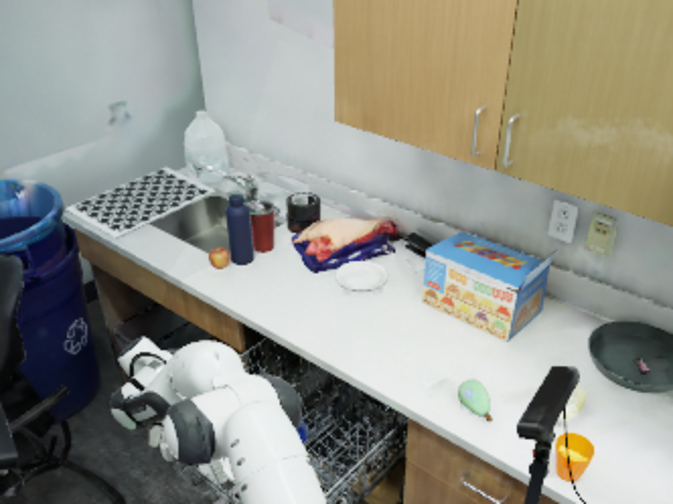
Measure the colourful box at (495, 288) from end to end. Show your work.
Physical span: about 32.8 cm
Endpoints: (423, 276), (543, 297)
Span in the image = sqrt((543 - 423)^2 + (297 - 276)^2) = 122 px
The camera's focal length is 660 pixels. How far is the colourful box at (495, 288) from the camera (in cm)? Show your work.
Distance from the camera = focal length * physical span / span in the image = 660 * 32.8 / 122 = 177.4 cm
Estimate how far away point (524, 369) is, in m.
1.654
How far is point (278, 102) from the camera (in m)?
2.291
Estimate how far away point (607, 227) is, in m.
1.713
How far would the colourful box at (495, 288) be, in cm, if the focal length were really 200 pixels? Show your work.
Distance from the camera = focal length * physical span / span in the image = 200 * 32.8 / 122 = 53.8 cm
